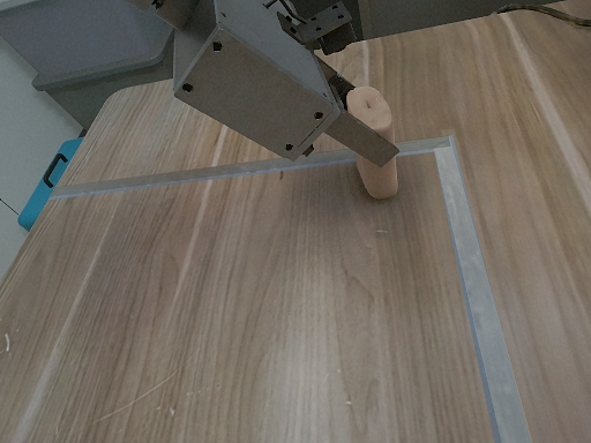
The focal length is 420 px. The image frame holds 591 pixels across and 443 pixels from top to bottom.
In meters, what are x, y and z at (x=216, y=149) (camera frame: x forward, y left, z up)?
(0.493, 0.092, 0.084)

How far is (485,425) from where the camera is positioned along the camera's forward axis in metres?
0.253

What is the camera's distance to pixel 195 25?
0.756 feet

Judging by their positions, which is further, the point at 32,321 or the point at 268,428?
the point at 32,321

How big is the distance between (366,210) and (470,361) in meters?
0.153

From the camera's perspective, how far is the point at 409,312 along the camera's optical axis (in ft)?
1.014

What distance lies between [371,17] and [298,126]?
5.489 ft

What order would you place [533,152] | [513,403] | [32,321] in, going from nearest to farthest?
[513,403]
[533,152]
[32,321]

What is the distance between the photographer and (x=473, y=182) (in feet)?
1.206

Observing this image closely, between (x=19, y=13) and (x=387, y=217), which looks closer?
(x=387, y=217)

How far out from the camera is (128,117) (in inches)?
23.29

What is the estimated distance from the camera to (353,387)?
286 millimetres

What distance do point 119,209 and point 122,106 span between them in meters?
0.219

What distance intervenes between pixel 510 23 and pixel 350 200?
1.035 feet

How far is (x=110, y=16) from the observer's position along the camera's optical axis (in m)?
1.347

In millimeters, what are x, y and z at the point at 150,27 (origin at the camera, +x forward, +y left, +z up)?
(1484, 509, 684)

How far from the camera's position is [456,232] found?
341mm
